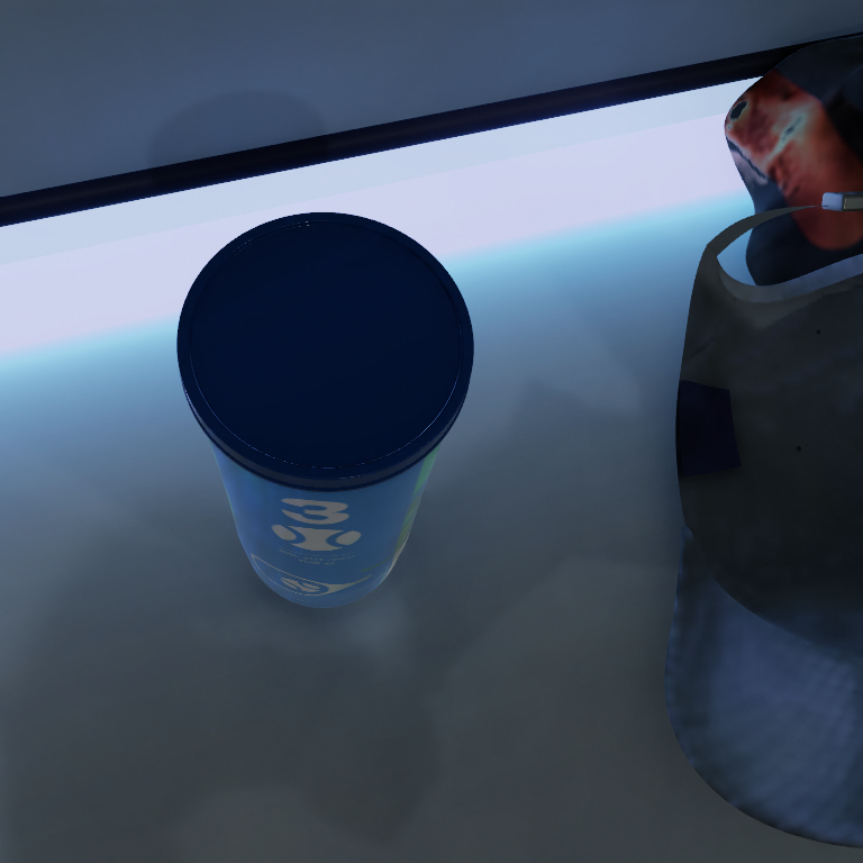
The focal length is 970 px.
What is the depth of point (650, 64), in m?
0.500
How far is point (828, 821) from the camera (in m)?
0.330
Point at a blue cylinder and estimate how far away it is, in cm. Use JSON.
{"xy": [396, 370], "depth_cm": 25.5}
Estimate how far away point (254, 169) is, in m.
0.465
